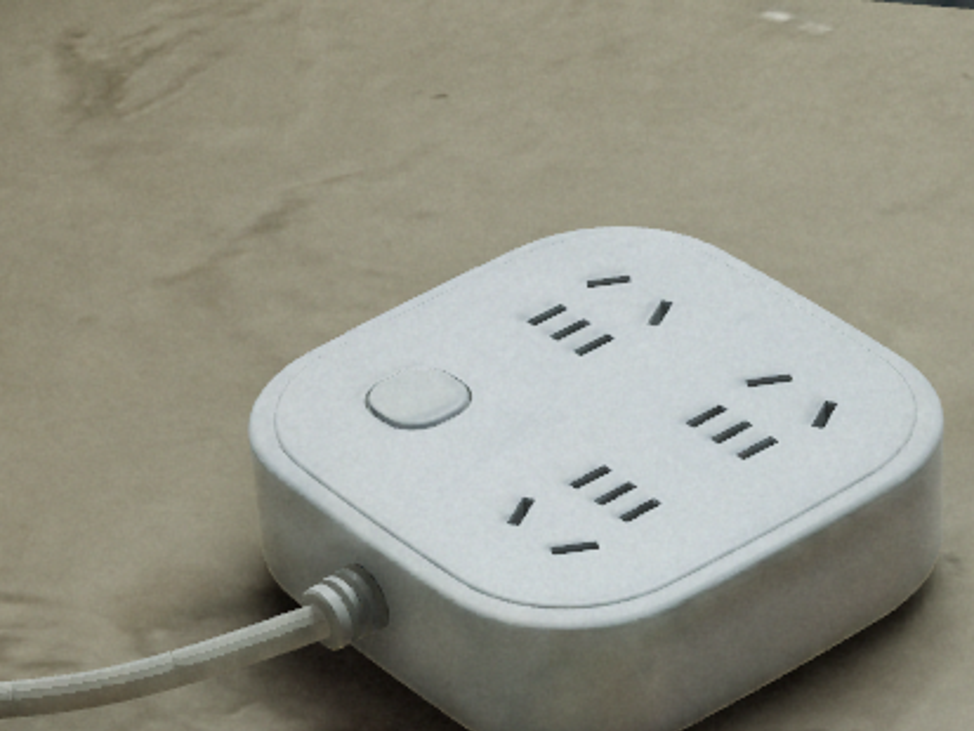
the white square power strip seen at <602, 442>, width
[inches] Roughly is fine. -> 4 in
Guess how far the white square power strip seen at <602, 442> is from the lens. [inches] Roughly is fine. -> 30 in
